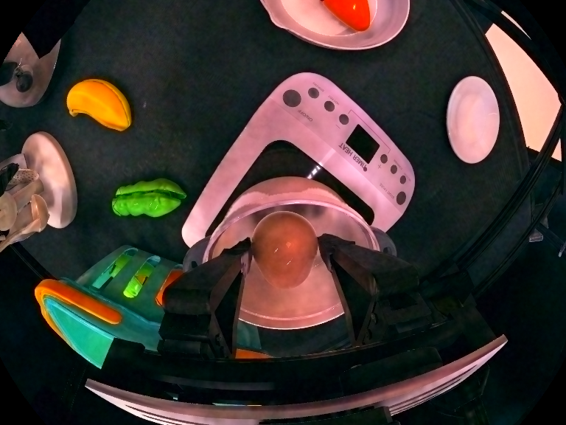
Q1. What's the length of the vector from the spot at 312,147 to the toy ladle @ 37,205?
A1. about 30.1 cm

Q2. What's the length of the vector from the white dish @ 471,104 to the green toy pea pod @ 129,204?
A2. about 36.4 cm

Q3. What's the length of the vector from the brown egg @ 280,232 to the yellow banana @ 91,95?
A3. about 19.1 cm

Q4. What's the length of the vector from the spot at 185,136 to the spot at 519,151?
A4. about 44.7 cm

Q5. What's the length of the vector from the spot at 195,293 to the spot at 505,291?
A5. about 56.6 cm

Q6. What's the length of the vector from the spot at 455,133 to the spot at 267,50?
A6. about 20.0 cm

